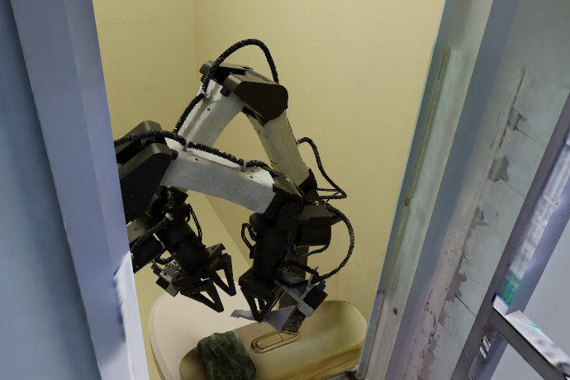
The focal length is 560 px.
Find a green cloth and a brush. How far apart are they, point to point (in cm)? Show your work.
Green cloth: at (218, 347), depth ≈ 112.0 cm
Brush: at (275, 317), depth ≈ 102.5 cm
Offset in the image plane ≈ 14.5 cm
Depth offset = 112.0 - 102.5 = 9.5 cm
Straight-line distance = √(offset in the image plane² + depth offset²) = √(14.5² + 9.5²) = 17.3 cm
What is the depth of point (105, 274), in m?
0.469
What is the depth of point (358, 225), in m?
1.628
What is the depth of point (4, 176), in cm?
39.8
